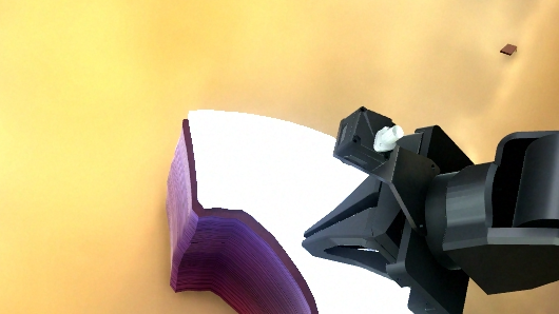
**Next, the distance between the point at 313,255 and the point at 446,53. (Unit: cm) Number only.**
28

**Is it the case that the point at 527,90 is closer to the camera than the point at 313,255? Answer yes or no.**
No.

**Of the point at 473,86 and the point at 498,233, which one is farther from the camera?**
point at 473,86

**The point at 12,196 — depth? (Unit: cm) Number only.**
139

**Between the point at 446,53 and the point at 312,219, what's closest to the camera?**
point at 312,219

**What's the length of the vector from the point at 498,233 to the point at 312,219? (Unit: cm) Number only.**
18

